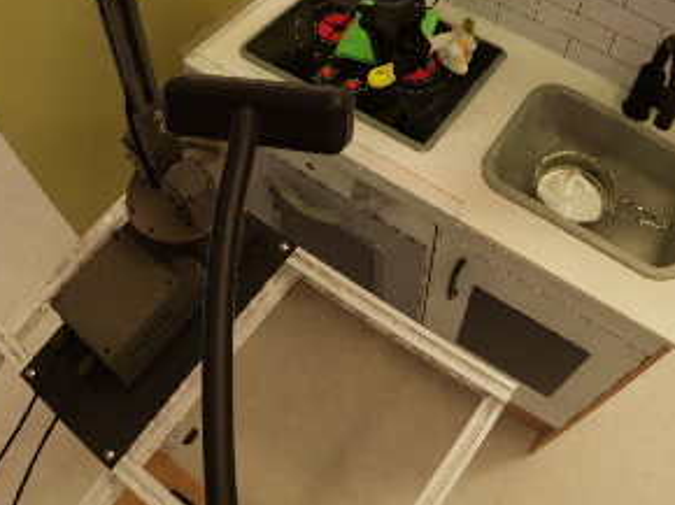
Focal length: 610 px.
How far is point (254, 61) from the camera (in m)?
0.70
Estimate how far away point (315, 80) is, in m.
0.68
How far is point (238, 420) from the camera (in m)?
1.12
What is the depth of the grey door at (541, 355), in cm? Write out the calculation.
Real span ≈ 26.6 cm
Edges: (428, 289), (605, 393)
Span in pixels = sqrt((605 - 428)^2 + (393 - 289)^2) = 205 px
Distance = focal length * real span / span in pixels = 610 * 26.6 / 205 = 79.2 cm
